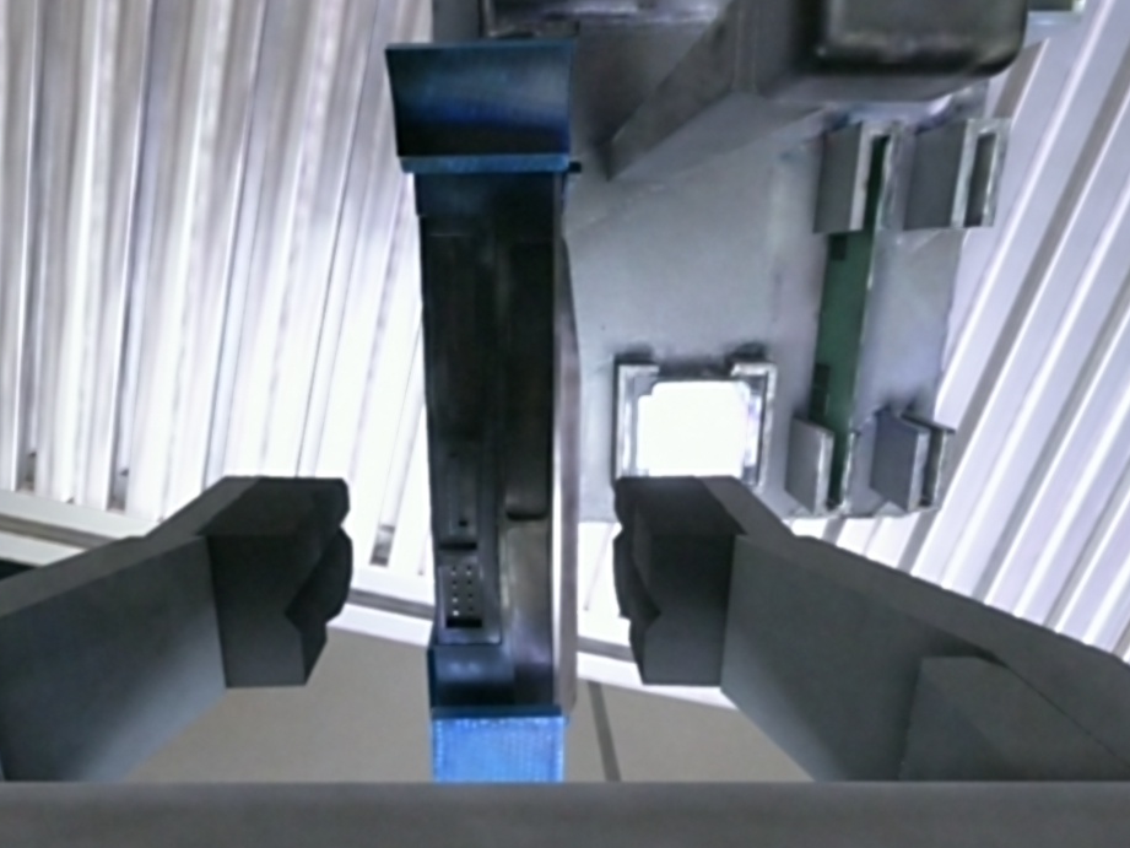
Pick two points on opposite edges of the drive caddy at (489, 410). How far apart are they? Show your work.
True size ≈ 2.0 cm
Opposite edges: (425, 415), (580, 405)
Size in pixels = √((580 - 425)² + (415 - 405)²) = 155 px
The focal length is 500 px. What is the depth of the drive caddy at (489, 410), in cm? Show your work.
Distance = focal length · true size / size in pixels = 500 · 2.0 / 155 = 6.5 cm
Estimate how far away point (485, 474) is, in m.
0.062
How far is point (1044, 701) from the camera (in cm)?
2.9
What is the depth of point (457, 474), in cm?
6.2
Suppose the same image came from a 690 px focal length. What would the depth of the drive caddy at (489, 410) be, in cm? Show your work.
Distance = focal length · true size / size in pixels = 690 · 2.0 / 155 = 8.9 cm
